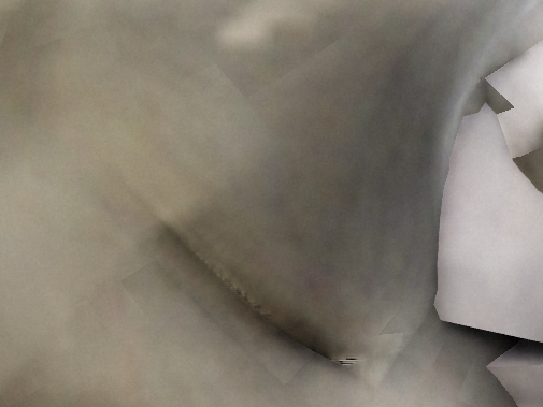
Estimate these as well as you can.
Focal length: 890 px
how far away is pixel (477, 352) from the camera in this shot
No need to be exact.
0.12 m
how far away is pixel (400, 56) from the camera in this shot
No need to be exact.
0.11 m
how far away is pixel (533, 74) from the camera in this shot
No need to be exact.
0.13 m
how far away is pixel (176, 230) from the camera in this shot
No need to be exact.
0.10 m
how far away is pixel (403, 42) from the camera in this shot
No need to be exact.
0.11 m
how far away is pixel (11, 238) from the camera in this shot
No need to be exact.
0.11 m
